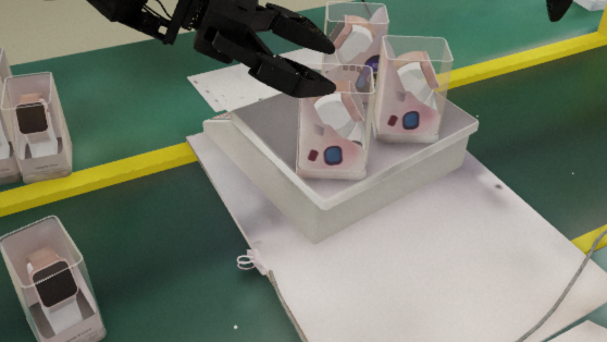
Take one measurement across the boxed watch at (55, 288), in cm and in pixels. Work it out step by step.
Actual size ≈ 7.9 cm
Edges: (20, 302), (88, 276)
Size in the image = √((88 - 20)² + (302 - 276)²) = 73 px
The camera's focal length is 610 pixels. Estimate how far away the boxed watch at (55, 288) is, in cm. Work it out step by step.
Depth = focal length × actual size / size in the image = 610 × 7.9 / 73 = 66.0 cm
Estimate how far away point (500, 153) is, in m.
1.035
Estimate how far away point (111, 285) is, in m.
0.777
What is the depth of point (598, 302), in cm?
76.7
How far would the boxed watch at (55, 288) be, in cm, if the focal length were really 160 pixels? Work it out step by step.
Depth = focal length × actual size / size in the image = 160 × 7.9 / 73 = 17.3 cm
